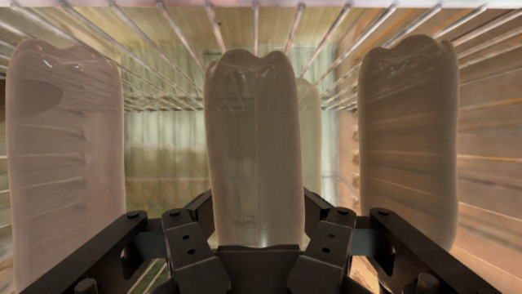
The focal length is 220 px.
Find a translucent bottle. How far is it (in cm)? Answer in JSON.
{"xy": [272, 191], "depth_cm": 10.4}
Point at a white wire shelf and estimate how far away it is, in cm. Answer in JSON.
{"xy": [347, 4], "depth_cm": 10.3}
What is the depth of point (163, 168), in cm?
46.9
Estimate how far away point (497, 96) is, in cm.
17.2
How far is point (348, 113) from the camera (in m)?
0.427
